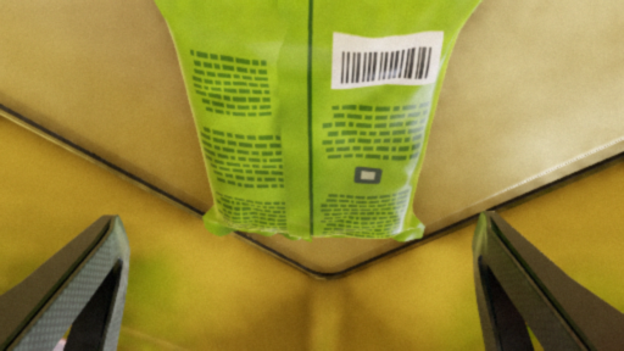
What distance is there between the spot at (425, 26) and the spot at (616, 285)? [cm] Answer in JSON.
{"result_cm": 10.8}
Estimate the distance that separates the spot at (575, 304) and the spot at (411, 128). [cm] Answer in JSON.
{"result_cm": 6.3}
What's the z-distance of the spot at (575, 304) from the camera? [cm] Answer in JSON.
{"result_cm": 10.2}
